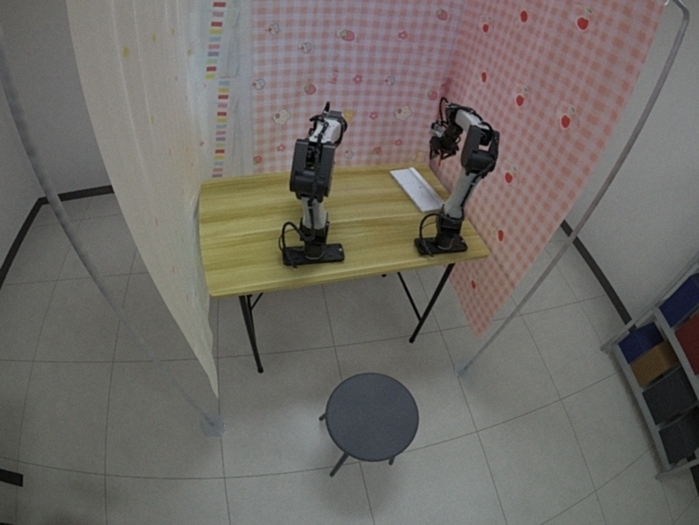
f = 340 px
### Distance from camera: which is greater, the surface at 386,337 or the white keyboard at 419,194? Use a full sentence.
In terms of distance to the camera, between the surface at 386,337 and the white keyboard at 419,194 the larger belongs to the surface at 386,337.

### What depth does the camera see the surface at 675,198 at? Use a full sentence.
The distance from the camera to the surface at 675,198 is 1.52 m.

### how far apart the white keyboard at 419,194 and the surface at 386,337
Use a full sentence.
Between the white keyboard at 419,194 and the surface at 386,337, the distance is 0.79 m.

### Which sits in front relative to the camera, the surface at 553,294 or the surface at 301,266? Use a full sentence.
Of the surface at 553,294 and the surface at 301,266, the camera is closer to the surface at 301,266.

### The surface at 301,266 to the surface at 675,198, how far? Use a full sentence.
The direct distance between the surface at 301,266 and the surface at 675,198 works out to 2.40 m.

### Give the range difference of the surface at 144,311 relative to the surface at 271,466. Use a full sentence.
The depth of the surface at 144,311 exceeds that of the surface at 271,466 by 0.41 m.

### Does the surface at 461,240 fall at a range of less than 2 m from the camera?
yes

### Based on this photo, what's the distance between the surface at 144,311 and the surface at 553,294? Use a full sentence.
Measured point to point, the surface at 144,311 and the surface at 553,294 are 2.64 m apart.

